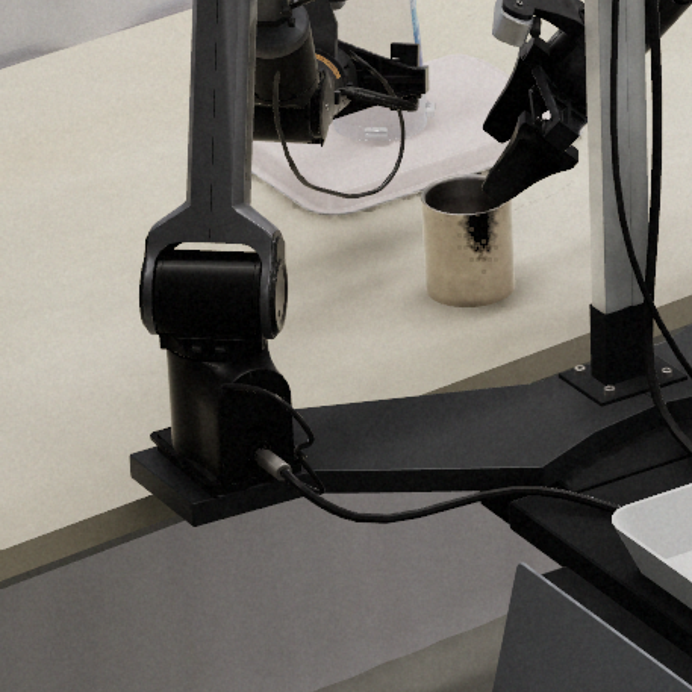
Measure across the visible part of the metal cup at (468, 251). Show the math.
Actual size: about 10.5 cm
Edges: (464, 174), (471, 307)
Size in the image = sqrt((471 - 464)^2 + (307 - 174)^2) = 133 px
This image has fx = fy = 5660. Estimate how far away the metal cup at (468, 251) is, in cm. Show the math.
Depth = focal length * actual size / size in the image = 5660 * 10.5 / 133 = 446.8 cm
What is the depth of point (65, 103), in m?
4.673
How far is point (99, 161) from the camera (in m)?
4.577
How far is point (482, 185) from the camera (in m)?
4.273
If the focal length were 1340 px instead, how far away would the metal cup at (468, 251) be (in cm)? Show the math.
Depth = focal length * actual size / size in the image = 1340 * 10.5 / 133 = 105.8 cm
